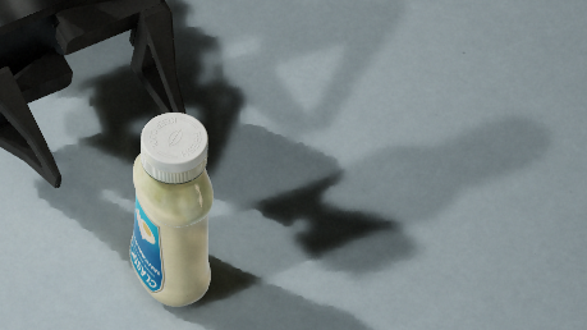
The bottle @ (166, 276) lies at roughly 6.3 ft from the camera.
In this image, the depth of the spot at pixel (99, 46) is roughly 6.9 ft.
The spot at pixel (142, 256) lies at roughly 6.4 ft from the camera.
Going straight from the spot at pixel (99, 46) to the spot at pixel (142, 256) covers 0.7 ft.
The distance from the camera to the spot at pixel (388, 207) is 6.6 ft.
